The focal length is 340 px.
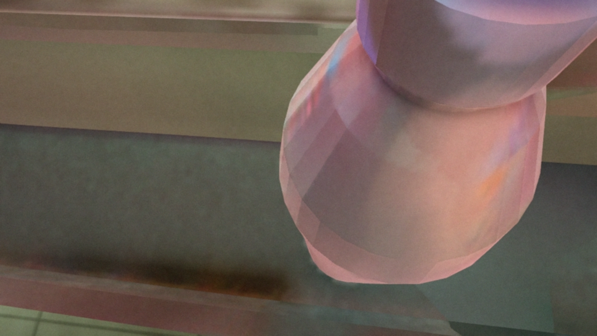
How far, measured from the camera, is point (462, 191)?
0.207ft

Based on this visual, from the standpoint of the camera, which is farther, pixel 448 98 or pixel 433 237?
pixel 433 237

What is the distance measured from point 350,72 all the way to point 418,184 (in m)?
0.024

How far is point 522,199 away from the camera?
76 mm

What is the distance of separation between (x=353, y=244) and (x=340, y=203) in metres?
0.014

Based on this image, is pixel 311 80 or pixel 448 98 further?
pixel 311 80

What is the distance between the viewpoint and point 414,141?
57 millimetres

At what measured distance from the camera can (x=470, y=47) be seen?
1.41 inches

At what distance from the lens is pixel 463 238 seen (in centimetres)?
7.5

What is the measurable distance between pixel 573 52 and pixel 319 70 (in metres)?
0.046

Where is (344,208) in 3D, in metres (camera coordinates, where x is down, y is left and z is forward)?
(0.009, -0.010, 0.077)

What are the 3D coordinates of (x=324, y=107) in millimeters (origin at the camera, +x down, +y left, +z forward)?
(-12, -5, 69)

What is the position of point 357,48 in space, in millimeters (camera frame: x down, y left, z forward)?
(-21, -10, 61)

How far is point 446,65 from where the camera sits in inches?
1.56

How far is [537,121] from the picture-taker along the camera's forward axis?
6.0 cm

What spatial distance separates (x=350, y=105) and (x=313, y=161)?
20 mm

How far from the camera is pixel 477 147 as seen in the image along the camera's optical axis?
0.057 meters

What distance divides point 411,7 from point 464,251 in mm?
63

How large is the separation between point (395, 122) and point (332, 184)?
0.023m

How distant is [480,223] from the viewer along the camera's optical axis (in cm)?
7.2
